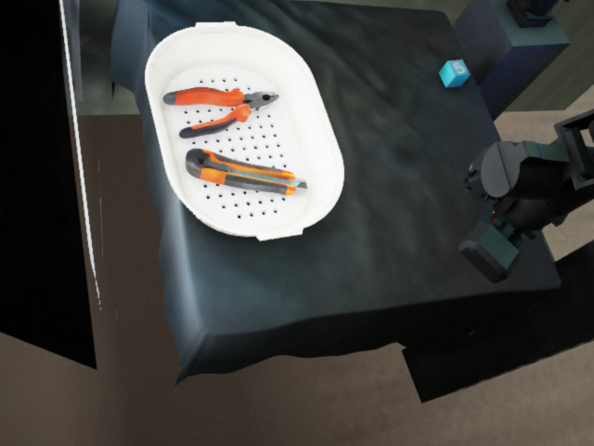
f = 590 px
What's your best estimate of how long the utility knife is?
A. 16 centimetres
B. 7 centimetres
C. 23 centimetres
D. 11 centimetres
A. 16 centimetres
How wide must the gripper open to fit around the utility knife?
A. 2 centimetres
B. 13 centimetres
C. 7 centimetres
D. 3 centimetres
D. 3 centimetres
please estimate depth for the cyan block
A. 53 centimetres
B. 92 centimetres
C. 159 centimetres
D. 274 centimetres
B. 92 centimetres
